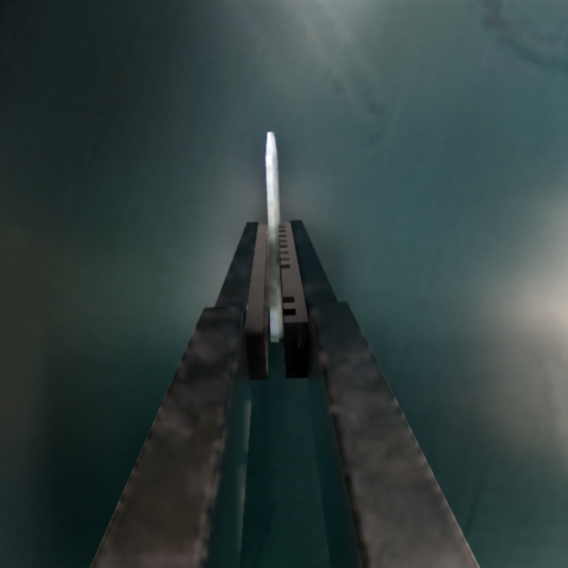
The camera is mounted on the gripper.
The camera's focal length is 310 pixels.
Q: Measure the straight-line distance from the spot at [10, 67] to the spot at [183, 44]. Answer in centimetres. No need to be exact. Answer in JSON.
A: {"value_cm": 6}
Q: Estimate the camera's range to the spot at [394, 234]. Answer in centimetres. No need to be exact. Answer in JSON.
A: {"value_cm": 11}
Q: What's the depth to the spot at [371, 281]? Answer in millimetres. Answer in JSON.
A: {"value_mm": 107}
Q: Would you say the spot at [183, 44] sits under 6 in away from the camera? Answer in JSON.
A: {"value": true}
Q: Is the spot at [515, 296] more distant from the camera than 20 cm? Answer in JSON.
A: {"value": false}
